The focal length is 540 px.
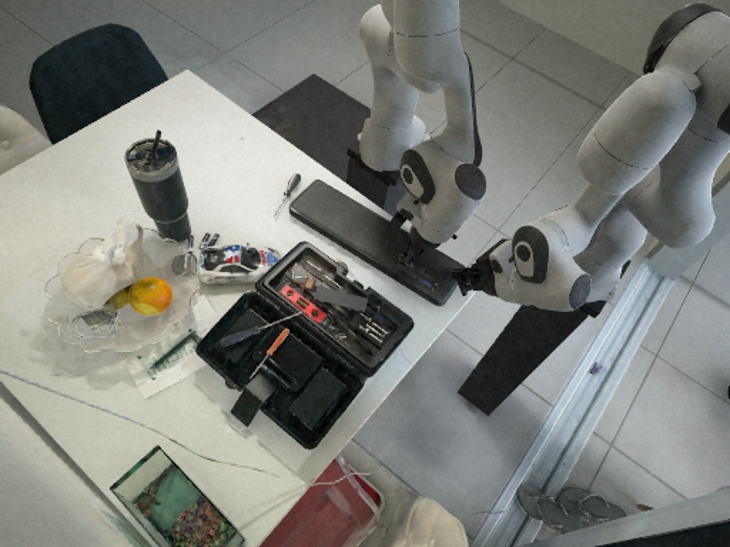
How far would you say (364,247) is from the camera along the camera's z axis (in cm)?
130.4

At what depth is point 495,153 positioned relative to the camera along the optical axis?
2.72m

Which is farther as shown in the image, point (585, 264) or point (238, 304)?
point (585, 264)

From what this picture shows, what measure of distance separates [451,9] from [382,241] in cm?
58.6

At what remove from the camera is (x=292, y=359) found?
1084 millimetres

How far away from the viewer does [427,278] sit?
1279 mm

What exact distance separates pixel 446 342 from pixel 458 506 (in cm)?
60.1

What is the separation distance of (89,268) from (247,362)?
0.37 meters

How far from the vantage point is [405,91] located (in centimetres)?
128.5

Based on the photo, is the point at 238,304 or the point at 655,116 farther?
the point at 238,304

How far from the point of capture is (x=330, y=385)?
1.06m

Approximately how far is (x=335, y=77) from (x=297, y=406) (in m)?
2.26

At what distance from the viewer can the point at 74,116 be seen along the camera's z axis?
1.65 metres

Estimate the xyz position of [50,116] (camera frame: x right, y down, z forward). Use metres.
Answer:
(-0.942, -0.472, 1.609)

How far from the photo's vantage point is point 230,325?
113.5 cm

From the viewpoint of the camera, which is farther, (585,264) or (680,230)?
(585,264)

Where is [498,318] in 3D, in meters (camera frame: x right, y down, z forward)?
(0.548, 0.185, 2.206)
